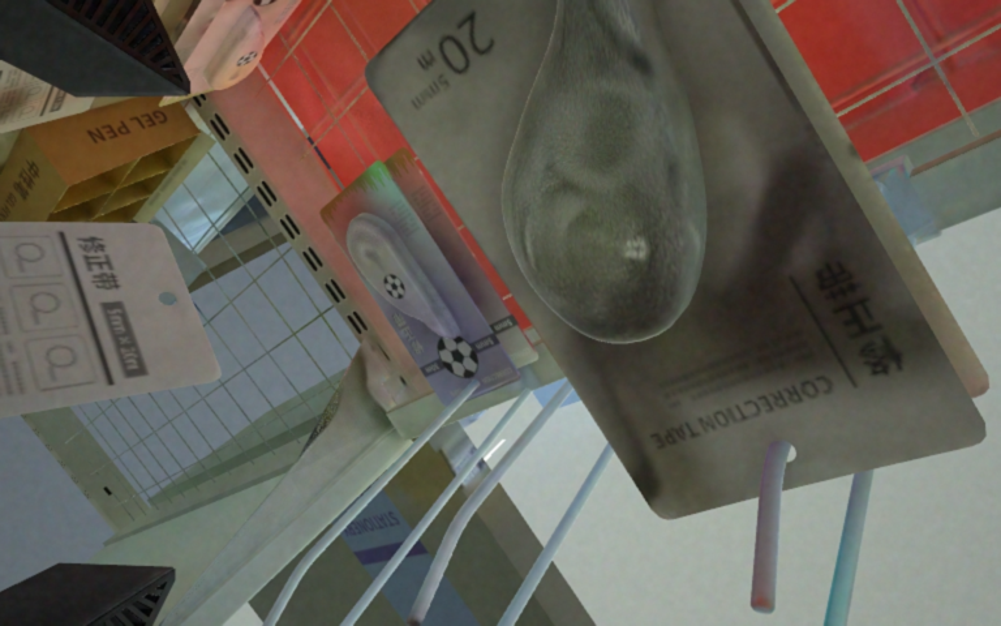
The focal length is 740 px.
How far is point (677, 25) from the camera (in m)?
0.167
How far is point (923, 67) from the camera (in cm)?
37.3
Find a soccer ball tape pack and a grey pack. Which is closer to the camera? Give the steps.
Soccer ball tape pack: at (383, 238), depth ≈ 46.1 cm
Grey pack: at (704, 269), depth ≈ 18.7 cm
Compare the depths: 18.7 < 46.1
Answer: grey pack
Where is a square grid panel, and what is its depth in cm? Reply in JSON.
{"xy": [961, 108], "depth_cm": 37.4}
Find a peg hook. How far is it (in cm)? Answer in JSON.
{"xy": [776, 464], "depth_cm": 18.9}
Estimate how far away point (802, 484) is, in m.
0.197
